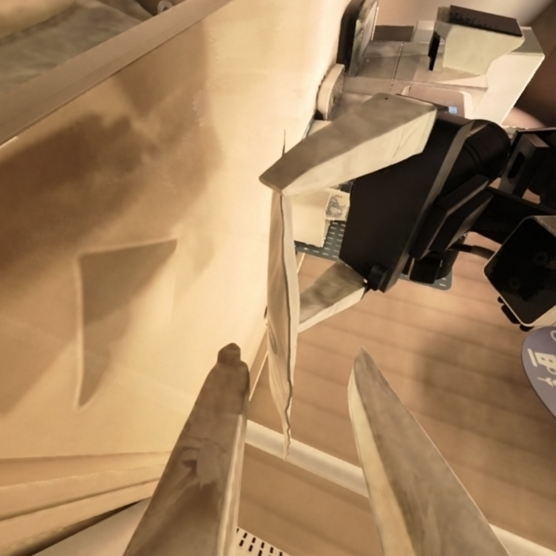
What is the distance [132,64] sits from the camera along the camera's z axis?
0.526 feet

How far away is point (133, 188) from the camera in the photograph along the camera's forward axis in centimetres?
18.9

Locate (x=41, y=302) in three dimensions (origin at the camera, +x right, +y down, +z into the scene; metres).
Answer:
(-0.139, 0.014, 0.151)

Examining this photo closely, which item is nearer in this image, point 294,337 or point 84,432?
point 294,337

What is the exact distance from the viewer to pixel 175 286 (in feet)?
0.908

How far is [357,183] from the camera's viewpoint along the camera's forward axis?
6.15 inches

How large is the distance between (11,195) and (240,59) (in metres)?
0.262

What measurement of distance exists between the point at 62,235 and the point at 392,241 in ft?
0.642

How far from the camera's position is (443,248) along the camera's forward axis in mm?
153

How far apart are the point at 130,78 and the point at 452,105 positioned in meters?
0.728

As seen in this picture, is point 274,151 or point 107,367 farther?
point 274,151

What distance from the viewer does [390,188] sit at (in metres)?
0.140

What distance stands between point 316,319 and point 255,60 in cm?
32.3

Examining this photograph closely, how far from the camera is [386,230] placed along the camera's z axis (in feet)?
0.510

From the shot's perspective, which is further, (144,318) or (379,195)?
(144,318)

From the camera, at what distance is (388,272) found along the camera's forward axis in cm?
17.0

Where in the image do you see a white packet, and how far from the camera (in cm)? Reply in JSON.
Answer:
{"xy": [288, 317], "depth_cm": 5.5}

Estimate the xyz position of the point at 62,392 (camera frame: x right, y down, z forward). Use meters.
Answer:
(-0.150, 0.079, 0.183)
